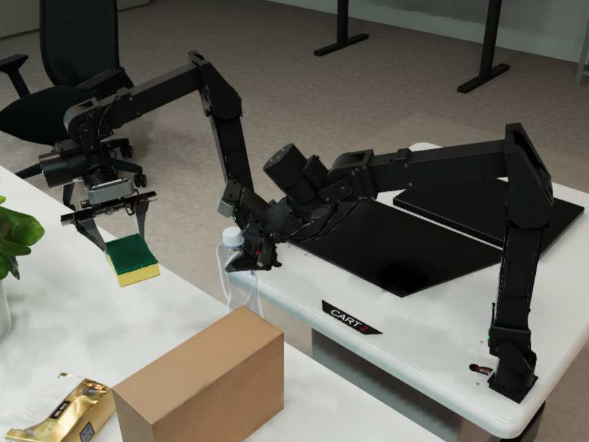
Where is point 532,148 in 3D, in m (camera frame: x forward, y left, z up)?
(0.834, -0.319, 0.098)

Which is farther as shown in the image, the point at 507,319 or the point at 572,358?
the point at 572,358

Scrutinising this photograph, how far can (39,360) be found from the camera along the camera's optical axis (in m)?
1.136

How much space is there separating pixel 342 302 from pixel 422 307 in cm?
15.9

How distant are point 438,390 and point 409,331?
0.457 feet

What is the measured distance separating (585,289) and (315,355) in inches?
24.86

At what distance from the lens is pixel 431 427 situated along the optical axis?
4.380 feet

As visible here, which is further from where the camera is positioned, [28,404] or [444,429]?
[444,429]

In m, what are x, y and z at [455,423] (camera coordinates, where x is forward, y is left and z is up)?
(1.278, -0.331, -0.415)

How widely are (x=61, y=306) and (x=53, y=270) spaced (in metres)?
0.137

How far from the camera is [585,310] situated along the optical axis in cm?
120.6

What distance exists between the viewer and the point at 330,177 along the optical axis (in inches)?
35.24

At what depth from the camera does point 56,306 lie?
1262 millimetres

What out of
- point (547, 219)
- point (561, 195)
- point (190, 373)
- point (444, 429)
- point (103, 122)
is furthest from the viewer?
point (561, 195)

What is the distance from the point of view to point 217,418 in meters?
0.896

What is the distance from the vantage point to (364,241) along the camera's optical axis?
141.2cm

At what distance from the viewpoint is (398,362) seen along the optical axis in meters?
1.112
